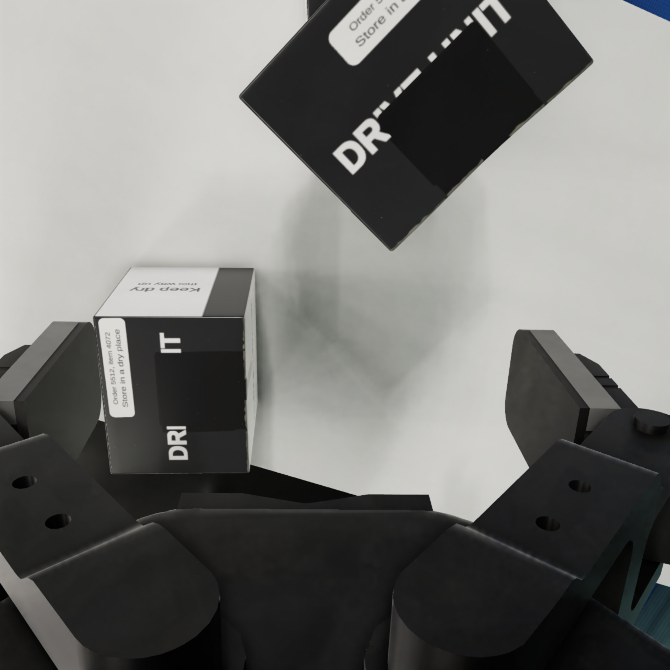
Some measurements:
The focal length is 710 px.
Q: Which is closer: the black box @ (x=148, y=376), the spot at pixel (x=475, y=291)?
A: The black box @ (x=148, y=376)
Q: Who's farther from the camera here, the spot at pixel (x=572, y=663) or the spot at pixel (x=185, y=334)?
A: The spot at pixel (x=185, y=334)
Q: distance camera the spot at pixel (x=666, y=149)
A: 0.263 meters
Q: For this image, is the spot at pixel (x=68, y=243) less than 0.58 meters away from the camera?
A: Yep
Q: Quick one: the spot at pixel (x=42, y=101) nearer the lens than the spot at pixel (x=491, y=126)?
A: Nope
